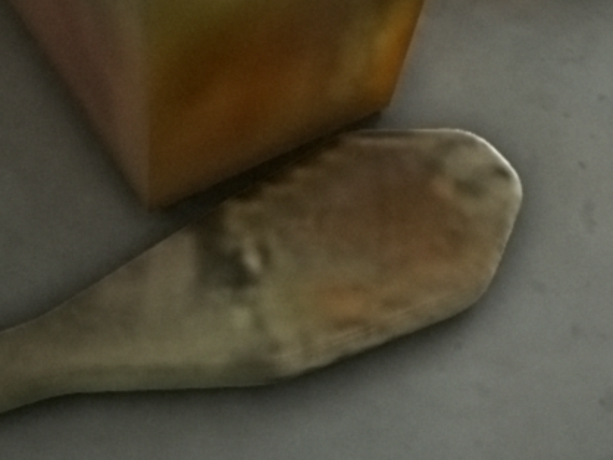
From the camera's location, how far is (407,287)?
18.6 centimetres

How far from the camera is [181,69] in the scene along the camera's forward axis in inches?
6.34

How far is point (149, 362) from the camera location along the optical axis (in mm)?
169

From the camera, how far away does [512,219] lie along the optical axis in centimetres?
20.1

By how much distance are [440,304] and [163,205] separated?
0.065 metres

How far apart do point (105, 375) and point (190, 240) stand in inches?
1.32

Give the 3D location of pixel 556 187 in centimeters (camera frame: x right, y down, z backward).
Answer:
(6.4, -1.1, -21.8)

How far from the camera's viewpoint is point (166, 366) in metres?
0.169

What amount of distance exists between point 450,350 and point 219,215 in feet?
0.190

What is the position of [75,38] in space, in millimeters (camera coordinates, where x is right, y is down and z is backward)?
(-52, -43, -188)

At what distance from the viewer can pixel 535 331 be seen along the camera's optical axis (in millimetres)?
195

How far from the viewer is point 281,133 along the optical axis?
0.662 ft

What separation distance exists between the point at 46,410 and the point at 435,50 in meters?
0.141

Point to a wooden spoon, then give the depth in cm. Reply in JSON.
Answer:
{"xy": [424, 219], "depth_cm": 19.7}

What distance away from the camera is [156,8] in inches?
5.66
